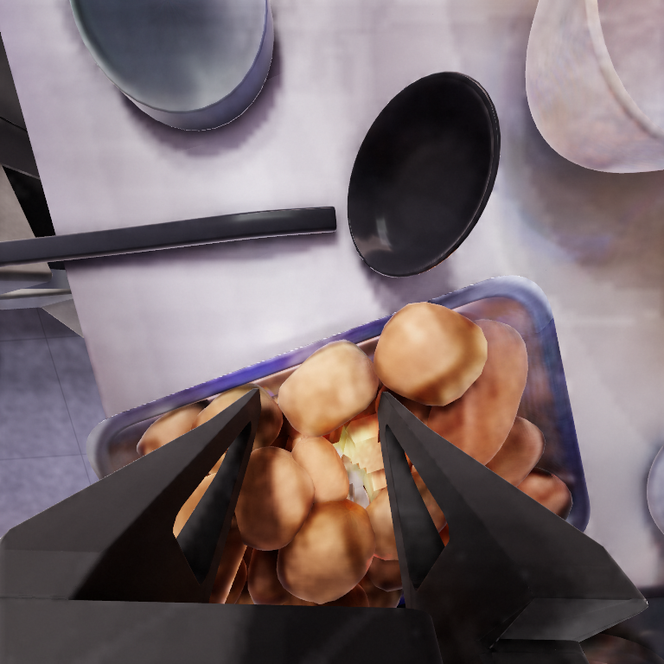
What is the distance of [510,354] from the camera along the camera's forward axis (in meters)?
0.106

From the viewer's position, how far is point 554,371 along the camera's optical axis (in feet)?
0.402

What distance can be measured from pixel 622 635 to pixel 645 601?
347mm

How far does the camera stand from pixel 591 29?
0.075m

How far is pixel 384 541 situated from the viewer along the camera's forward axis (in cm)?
11.4

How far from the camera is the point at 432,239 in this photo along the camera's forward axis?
0.117 metres

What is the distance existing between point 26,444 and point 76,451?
24.1 centimetres

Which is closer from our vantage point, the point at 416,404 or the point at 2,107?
the point at 416,404

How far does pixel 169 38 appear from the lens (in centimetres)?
11.0

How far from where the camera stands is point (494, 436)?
0.365 feet

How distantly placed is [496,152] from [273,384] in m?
0.153

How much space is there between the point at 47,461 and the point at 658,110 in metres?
2.066

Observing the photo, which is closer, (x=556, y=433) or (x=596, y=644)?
(x=556, y=433)

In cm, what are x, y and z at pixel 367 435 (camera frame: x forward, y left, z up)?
(12.7, -2.0, -5.7)

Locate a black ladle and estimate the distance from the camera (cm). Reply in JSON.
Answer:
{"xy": [398, 204], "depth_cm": 12.9}

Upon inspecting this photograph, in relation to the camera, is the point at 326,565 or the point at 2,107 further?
the point at 2,107

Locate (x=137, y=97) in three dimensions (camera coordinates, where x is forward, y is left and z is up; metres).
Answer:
(0.114, 0.096, 0.115)

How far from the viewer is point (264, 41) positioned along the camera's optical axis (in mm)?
112
